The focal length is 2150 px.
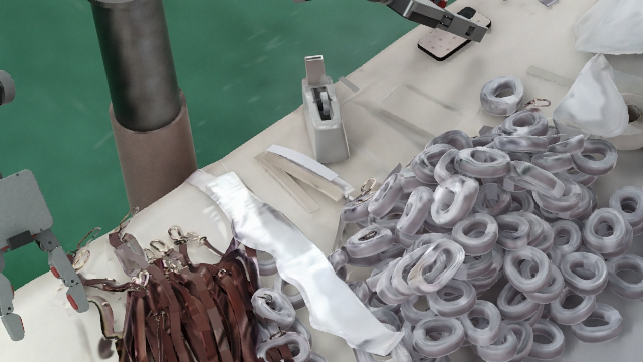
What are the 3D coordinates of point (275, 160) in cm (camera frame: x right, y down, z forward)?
(-9.1, -4.1, 427.3)

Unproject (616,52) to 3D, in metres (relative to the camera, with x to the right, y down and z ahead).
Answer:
(0.593, -0.258, 4.313)

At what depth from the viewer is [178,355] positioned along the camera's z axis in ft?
12.769

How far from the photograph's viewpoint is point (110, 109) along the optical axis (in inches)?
170.14

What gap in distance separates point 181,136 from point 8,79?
1.928 feet

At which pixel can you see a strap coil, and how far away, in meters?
(520, 234), 3.848 meters

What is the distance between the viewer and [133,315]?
13.004 ft

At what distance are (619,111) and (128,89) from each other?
0.952 metres

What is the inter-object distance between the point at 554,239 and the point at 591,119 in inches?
10.50

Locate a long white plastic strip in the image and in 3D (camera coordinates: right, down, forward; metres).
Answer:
[291, 261], at (-0.055, 0.151, 3.993)

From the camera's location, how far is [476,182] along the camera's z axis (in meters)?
3.862

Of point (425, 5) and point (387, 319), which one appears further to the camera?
point (425, 5)

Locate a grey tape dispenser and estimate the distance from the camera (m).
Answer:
[327, 133], 4.216 m

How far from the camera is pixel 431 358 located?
3.829 meters

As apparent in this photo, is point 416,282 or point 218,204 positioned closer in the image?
point 416,282

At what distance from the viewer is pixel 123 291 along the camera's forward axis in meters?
4.043

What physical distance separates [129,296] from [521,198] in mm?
761

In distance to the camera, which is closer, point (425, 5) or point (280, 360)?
point (280, 360)

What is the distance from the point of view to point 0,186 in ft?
12.279

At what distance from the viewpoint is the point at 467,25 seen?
4382 mm
